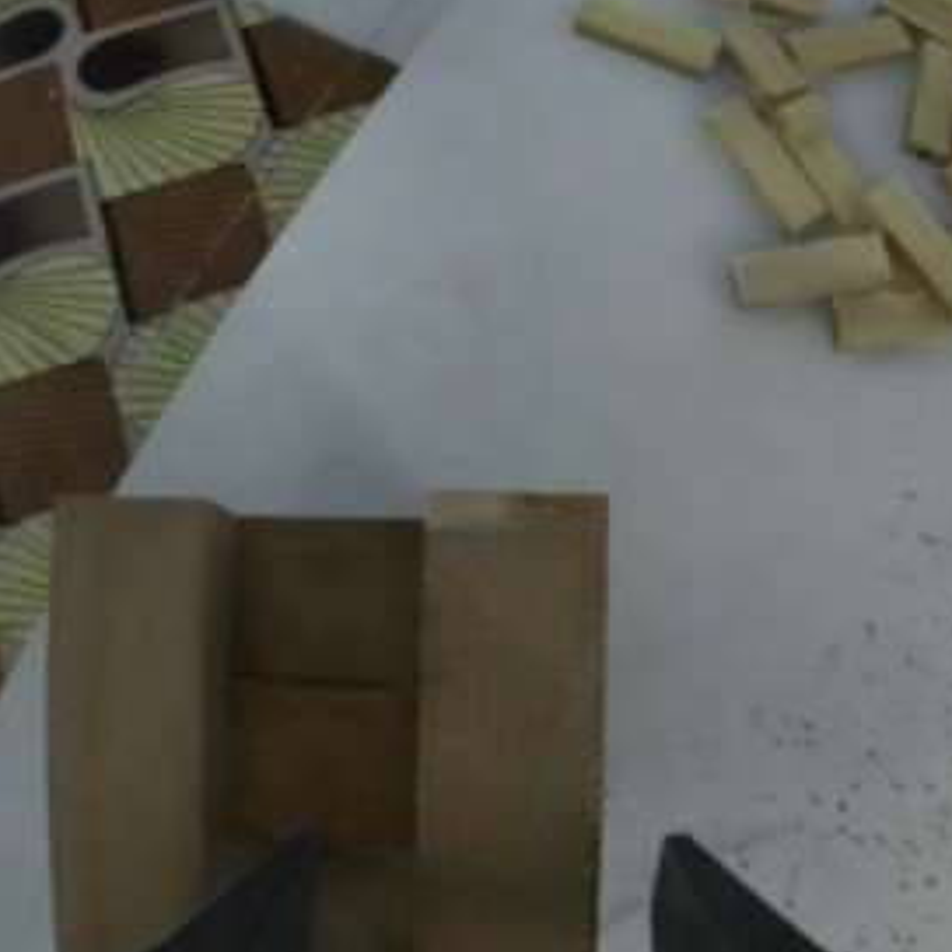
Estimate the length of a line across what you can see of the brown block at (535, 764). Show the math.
Actual size ≈ 2.2 cm
Opposite edges: (420, 762), (604, 766)
Apparent size = √((604 − 420)² + (766 − 762)²) = 184 px
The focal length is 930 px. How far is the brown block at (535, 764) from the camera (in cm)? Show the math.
Depth = focal length × actual size / apparent size = 930 × 2.2 / 184 = 11.1 cm
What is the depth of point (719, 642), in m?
0.272
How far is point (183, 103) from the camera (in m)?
0.894
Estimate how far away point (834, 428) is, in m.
0.286
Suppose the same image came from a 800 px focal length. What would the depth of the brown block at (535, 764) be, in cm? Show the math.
Depth = focal length × actual size / apparent size = 800 × 2.2 / 184 = 9.6 cm
